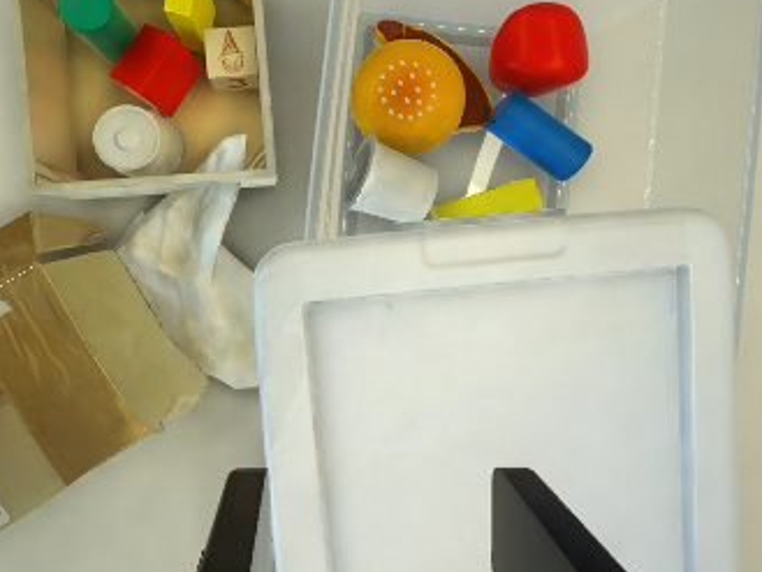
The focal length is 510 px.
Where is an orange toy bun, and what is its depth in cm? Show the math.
Location: (399, 103)
Edge pixels: (357, 69), (460, 121)
Size in pixels = sqrt((460 - 357)**2 + (121 - 69)**2) = 115 px
Actual size ~ 7.2 cm
Depth = focal length * actual size / size in pixels = 510 * 7.2 / 115 = 31.9 cm
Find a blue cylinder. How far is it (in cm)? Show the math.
Location: (547, 151)
Edge pixels: (496, 106), (580, 166)
Size in pixels = sqrt((580 - 496)**2 + (166 - 106)**2) = 103 px
Actual size ~ 6.3 cm
Depth = focal length * actual size / size in pixels = 510 * 6.3 / 103 = 31.2 cm
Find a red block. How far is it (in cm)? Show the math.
Location: (172, 63)
Edge pixels: (139, 98), (178, 39)
Size in pixels = sqrt((178 - 139)**2 + (98 - 39)**2) = 71 px
Actual size ~ 4.1 cm
Depth = focal length * actual size / size in pixels = 510 * 4.1 / 71 = 29.5 cm
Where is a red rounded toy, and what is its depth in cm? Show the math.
Location: (533, 35)
Edge pixels: (538, 2), (538, 96)
Size in pixels = 96 - 2 = 94 px
Actual size ~ 5.3 cm
Depth = focal length * actual size / size in pixels = 510 * 5.3 / 94 = 28.8 cm
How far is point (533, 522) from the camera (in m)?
0.073
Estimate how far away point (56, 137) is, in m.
0.302
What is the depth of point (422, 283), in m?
0.208
